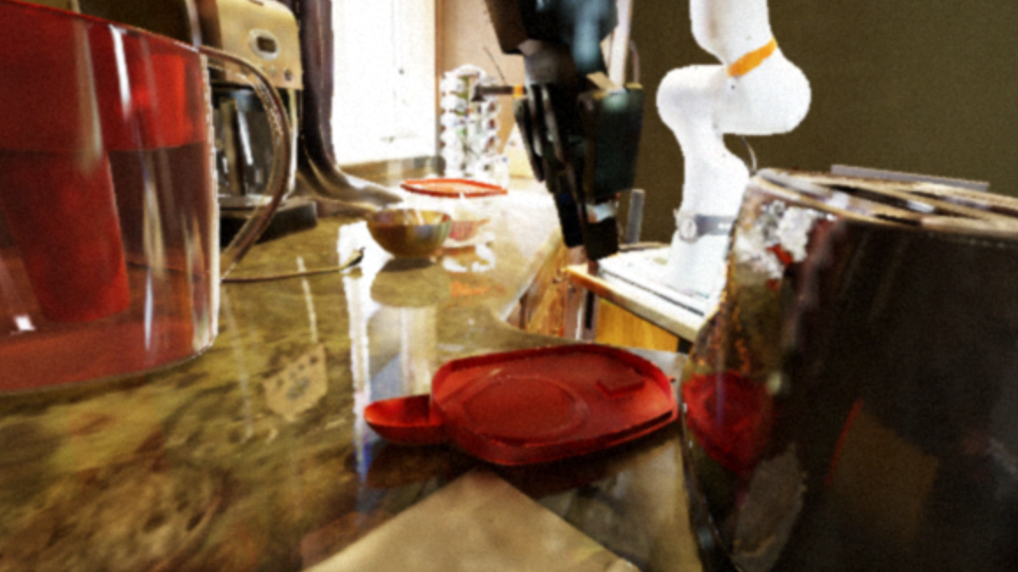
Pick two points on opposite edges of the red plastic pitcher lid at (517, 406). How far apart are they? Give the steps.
True size ≈ 22.7 cm
Opposite edges: (368, 425), (672, 387)
Size in pixels = √((672 - 368)² + (425 - 387)²) = 306 px
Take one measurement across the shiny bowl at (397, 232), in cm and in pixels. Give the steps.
True size ≈ 10.7 cm
Opposite edges: (369, 233), (449, 233)
Size in pixels = 449 - 369 = 80 px
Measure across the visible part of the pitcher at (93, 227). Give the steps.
True size ≈ 24.2 cm
Opposite edges: (93, 17), (93, 384)
Size in pixels = 384 - 17 = 367 px
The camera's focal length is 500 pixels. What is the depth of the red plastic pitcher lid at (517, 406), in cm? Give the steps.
Distance from the camera = focal length · true size / size in pixels = 500 · 22.7 / 306 = 37.1 cm
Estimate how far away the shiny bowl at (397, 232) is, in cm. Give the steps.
Distance from the camera = focal length · true size / size in pixels = 500 · 10.7 / 80 = 66.9 cm
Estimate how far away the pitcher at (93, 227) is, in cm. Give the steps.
Distance from the camera = focal length · true size / size in pixels = 500 · 24.2 / 367 = 33.0 cm
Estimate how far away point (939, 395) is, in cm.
17.8
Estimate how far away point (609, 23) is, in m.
0.257
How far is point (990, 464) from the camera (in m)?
0.179
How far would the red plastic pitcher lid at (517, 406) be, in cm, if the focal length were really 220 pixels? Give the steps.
Distance from the camera = focal length · true size / size in pixels = 220 · 22.7 / 306 = 16.3 cm
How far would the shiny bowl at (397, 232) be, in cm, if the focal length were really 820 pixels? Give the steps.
Distance from the camera = focal length · true size / size in pixels = 820 · 10.7 / 80 = 109.7 cm
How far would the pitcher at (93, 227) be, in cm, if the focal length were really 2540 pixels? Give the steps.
Distance from the camera = focal length · true size / size in pixels = 2540 · 24.2 / 367 = 167.5 cm
